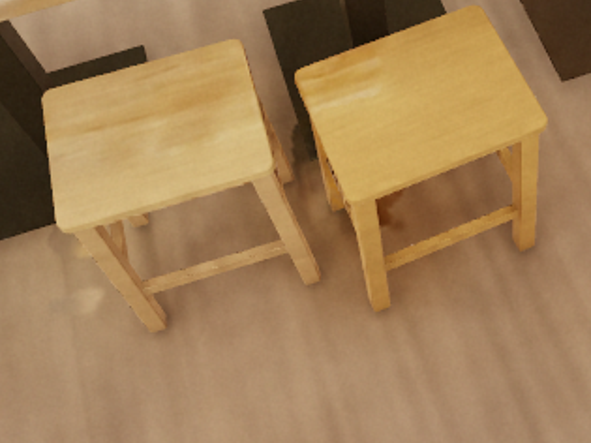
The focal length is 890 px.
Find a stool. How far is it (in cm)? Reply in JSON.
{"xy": [169, 160], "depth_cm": 129.4}
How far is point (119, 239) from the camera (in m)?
1.486
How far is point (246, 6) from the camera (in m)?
1.995
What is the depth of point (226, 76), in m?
1.363
